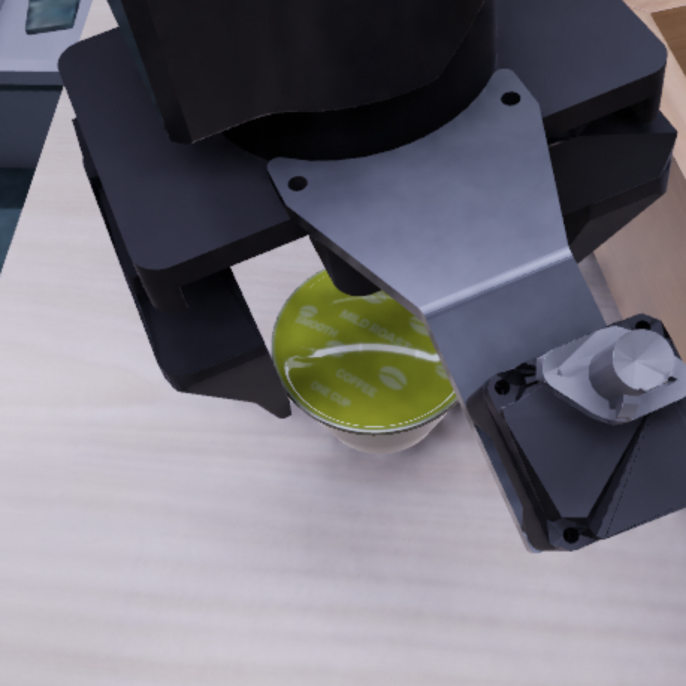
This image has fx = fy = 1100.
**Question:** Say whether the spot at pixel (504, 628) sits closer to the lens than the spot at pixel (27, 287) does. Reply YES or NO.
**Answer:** YES

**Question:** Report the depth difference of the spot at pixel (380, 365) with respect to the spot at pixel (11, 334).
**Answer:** roughly -0.061 m

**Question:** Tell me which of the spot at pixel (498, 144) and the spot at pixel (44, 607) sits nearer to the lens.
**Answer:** the spot at pixel (498, 144)

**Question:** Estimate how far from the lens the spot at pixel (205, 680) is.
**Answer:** roughly 0.273 m

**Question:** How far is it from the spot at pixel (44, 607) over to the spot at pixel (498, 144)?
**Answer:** roughly 0.177 m

